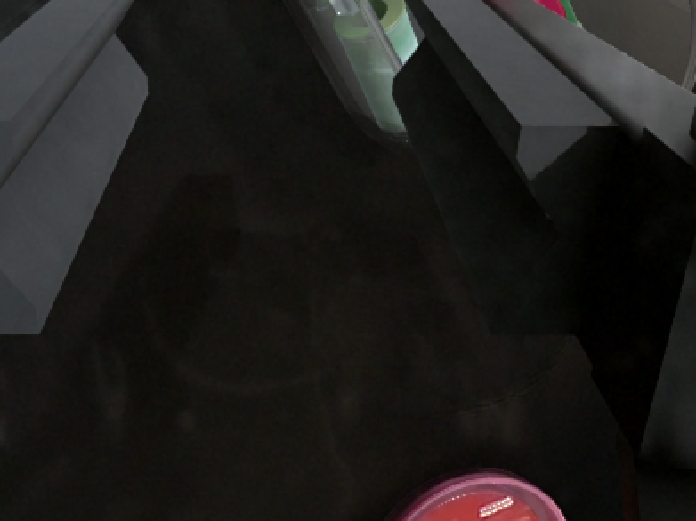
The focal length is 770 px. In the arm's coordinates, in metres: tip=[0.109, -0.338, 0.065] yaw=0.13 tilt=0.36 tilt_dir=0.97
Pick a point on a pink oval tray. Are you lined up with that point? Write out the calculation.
Pink oval tray: at (509, 479)
Where the gripper would land: (200, 33)
Error right in the image: about 0.086 m
Error up in the image: about -0.124 m
Image right, in the arm's axes = (cos(yaw), sin(yaw)) = (cos(0.13), sin(0.13)) = (0.992, 0.130)
Image up, in the arm's axes = (-sin(yaw), cos(yaw)) = (-0.130, 0.992)
Move = error right * image right + error up * image up = 0.086 * (0.992, 0.130) + (-0.124) * (-0.130, 0.992) = (0.101, -0.112) m
New position = tip + move = (0.109, -0.338) + (0.101, -0.112) = (0.210, -0.450) m
Length of the move = sqrt(0.101^2 + (-0.112)^2) = 0.151 m
Lined up (within 0.02 m)? 0.151 >= 0.02, so no
